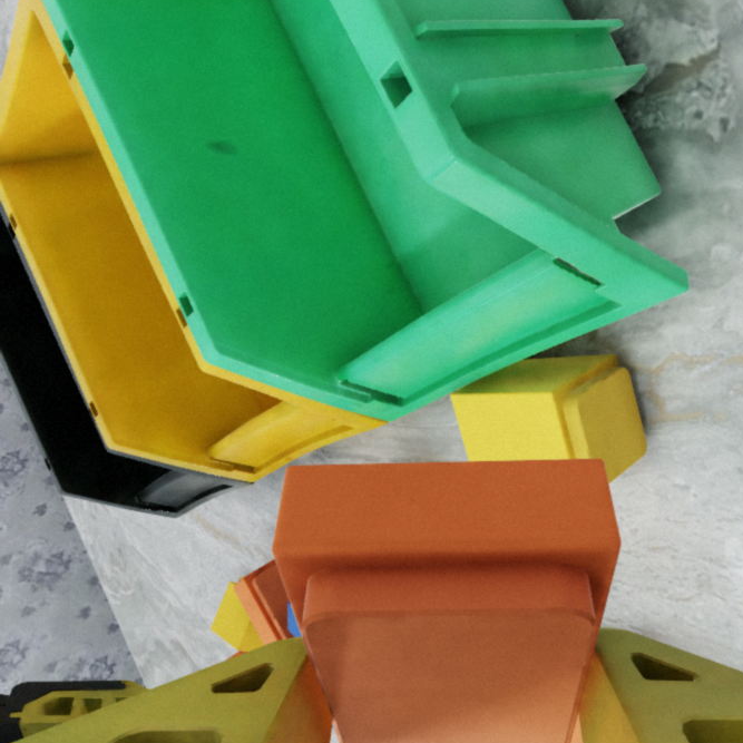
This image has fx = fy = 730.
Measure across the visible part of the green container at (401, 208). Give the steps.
Physical size ≈ 13.1 cm
Edges: (130, 195), (564, 4)
Size in the image = √((564 − 130)² + (195 − 4)²) = 474 px
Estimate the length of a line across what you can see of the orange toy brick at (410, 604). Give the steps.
Physical size ≈ 3.1 cm
Edges: (291, 604), (605, 604)
Size in the image = 605 − 291 = 314 px
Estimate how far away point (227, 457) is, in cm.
31.5
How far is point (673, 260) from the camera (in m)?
0.190
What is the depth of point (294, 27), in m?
0.264
